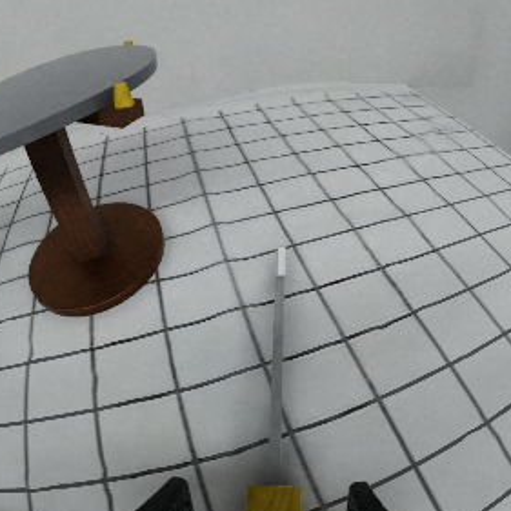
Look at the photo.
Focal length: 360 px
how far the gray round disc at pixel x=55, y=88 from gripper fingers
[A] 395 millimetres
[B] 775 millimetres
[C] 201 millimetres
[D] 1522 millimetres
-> [C] 201 millimetres
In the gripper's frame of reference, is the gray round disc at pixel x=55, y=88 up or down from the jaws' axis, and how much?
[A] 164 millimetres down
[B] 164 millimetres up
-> [B] 164 millimetres up
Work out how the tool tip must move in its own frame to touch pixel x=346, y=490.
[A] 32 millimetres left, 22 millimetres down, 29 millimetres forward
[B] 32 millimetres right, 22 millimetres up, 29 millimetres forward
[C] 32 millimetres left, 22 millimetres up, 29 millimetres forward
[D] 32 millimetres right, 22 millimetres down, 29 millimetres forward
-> [D] 32 millimetres right, 22 millimetres down, 29 millimetres forward
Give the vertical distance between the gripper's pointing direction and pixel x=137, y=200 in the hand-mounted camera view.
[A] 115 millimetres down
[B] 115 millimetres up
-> [B] 115 millimetres up
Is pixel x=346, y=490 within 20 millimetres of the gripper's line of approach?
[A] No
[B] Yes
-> [A] No
